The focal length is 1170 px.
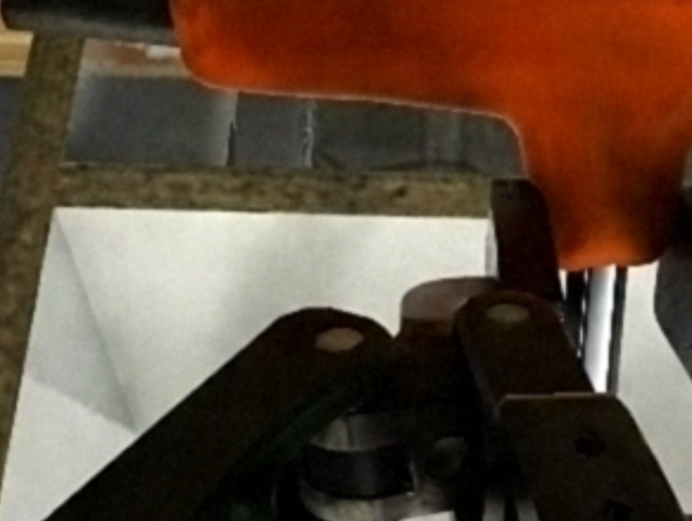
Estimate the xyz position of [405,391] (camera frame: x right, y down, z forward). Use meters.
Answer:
(0.006, 0.014, 0.122)

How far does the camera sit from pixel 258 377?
11.4 centimetres

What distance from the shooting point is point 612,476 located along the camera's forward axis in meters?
0.093

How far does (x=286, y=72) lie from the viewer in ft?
0.504

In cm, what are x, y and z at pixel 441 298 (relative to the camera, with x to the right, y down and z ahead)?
(1.1, 0.5, 13.9)

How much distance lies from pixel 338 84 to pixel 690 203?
0.050m

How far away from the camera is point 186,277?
0.949 feet

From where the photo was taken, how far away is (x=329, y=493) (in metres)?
0.124

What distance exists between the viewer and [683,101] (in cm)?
15.2

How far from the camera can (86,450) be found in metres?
0.303

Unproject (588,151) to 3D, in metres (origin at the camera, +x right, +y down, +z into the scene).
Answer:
(0.032, -0.015, 0.154)

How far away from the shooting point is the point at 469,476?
4.96 inches

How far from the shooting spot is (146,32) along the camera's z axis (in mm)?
159
